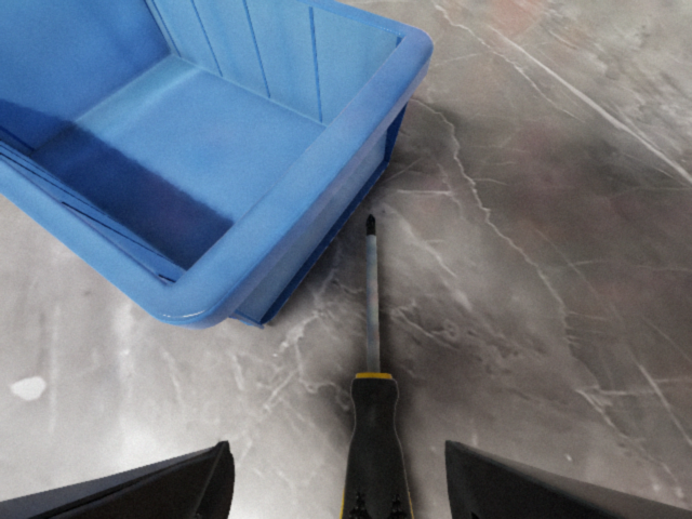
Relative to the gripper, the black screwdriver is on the right.
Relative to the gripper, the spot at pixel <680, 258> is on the right.
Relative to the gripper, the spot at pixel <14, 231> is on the left.
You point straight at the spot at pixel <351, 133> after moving zero centimetres right and nine centimetres up.
